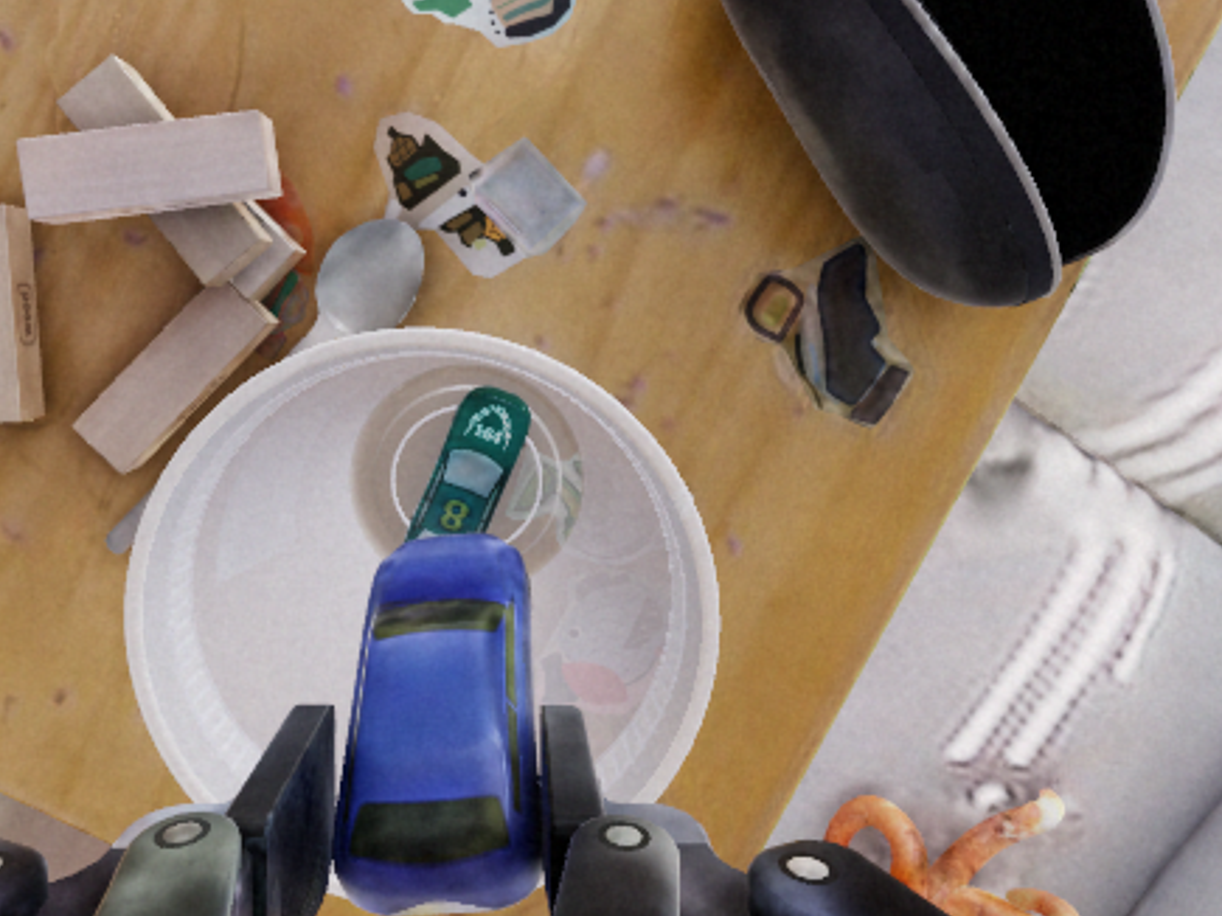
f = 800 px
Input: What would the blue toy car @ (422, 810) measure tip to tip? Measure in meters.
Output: 0.065 m
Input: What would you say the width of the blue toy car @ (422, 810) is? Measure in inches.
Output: 1.2 in
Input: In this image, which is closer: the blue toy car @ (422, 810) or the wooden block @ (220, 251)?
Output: The blue toy car
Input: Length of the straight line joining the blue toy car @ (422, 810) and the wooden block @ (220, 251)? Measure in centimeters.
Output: 19.6 cm
